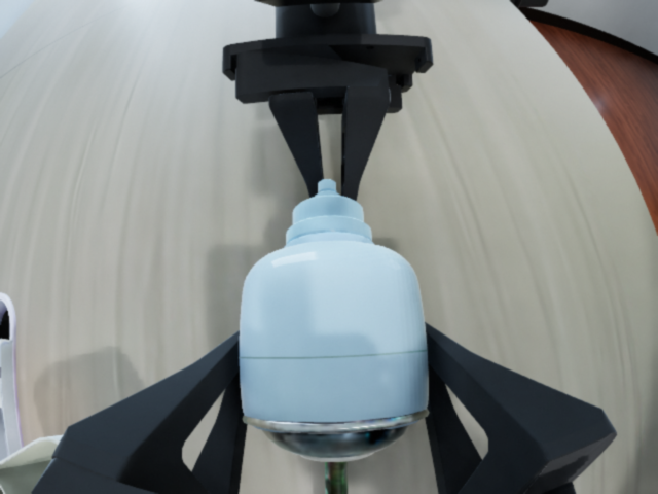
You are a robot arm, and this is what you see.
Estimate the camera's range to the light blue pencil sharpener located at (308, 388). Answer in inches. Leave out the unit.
3.1

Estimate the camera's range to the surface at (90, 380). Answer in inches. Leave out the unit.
6.2

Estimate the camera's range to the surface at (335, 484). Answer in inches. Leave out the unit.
3.3

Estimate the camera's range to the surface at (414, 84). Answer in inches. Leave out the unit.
9.1

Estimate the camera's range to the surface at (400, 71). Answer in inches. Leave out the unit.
6.5

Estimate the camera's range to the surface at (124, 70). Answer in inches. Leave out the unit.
10.2

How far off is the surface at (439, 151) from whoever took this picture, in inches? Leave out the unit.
8.2

